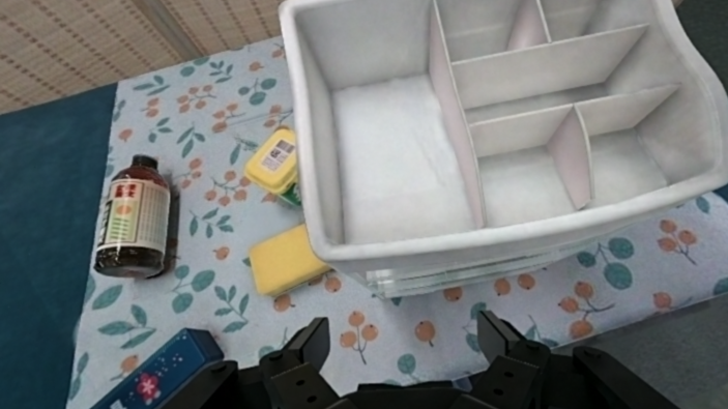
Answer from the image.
vertical distance from gripper axis to the brown bottle at [133, 229] (gripper frame)?
=> According to the wrist camera, the brown bottle at [133, 229] sits relative to the claw's center line at 4.9cm up.
How deep is the brown bottle at [133, 229] relative to the fingertips, in the gripper's pointing direction?
=> For the fingertips to be even with the brown bottle at [133, 229], the arm must advance 18.5cm.
What's the planar correction from the current tool axis to the point at [213, 242]?
=> To point right at the point at [213, 242], I need to shift 28.9cm to the left and 2.6cm up.
Give the horizontal offset in the image from the fingertips to the brown bottle at [133, 229].
=> For the fingers to line up with the brown bottle at [133, 229], the hand should shift 36.3cm to the left.
If the end effector travels 23cm straight along where it's pointed, does it stop short of the point at [390, 340]? True or false?
=> false
